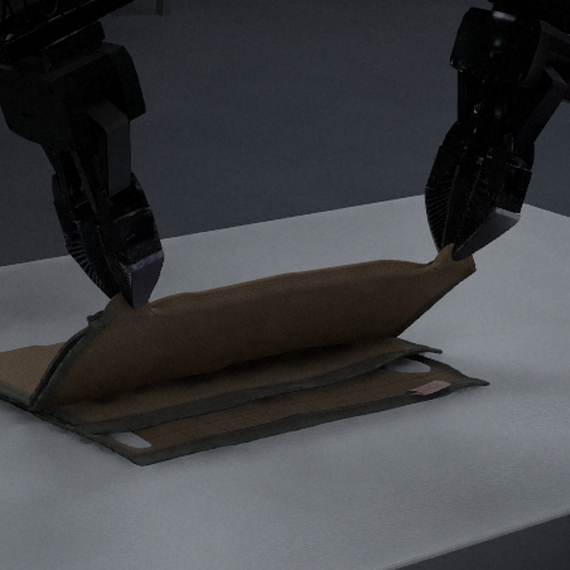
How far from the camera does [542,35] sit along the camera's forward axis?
5.698 ft

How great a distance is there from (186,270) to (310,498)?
49.6 centimetres

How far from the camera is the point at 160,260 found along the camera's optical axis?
156.3 centimetres

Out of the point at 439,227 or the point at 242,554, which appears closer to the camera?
the point at 242,554

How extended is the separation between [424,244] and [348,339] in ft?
1.12

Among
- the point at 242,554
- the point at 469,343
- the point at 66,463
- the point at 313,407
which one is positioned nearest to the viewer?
the point at 242,554

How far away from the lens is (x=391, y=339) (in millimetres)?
1862

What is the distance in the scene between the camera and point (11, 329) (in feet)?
6.05

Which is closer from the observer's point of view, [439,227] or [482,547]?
[439,227]

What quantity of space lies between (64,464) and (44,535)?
4.67 inches

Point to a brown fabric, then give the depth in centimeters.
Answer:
(302, 342), 180.1 centimeters

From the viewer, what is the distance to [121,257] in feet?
5.08

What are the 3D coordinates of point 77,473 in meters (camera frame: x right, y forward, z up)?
(-0.129, 1.575, -0.117)

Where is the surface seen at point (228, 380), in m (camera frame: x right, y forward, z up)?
(-0.039, 1.759, -0.066)

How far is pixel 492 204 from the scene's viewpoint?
1.75 metres

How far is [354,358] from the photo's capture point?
1.82 metres

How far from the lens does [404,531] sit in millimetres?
1525
